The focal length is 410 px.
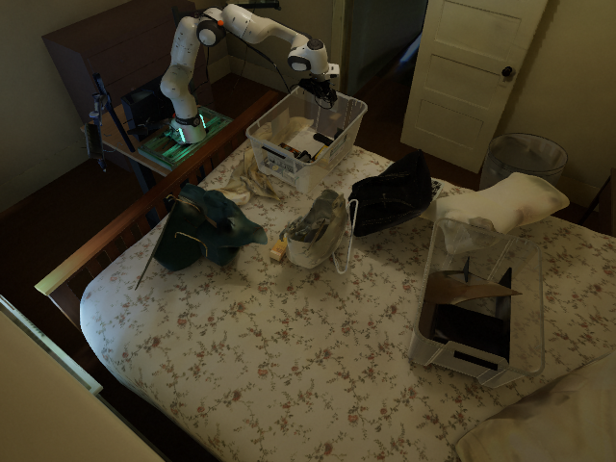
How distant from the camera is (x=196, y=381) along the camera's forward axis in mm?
1447

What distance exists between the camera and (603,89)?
2542mm

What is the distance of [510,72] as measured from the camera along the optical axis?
2678 mm

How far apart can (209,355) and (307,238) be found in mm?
610

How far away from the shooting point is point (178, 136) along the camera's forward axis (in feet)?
7.088

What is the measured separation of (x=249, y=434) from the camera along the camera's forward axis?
134.3 cm

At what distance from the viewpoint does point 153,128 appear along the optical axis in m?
2.139

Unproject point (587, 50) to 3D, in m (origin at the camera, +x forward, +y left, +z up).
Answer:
(2.464, -1.674, 1.080)

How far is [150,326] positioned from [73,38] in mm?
2214

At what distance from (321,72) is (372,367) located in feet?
4.171

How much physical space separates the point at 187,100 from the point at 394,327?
1.424m

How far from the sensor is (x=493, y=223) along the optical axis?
164.5 cm

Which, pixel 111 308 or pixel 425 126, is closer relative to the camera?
pixel 111 308

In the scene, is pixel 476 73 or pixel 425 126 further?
pixel 425 126

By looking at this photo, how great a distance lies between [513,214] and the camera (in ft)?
5.462

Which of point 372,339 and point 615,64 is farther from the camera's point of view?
point 615,64

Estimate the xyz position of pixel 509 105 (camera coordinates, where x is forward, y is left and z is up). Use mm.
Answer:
(2931, -1436, 894)
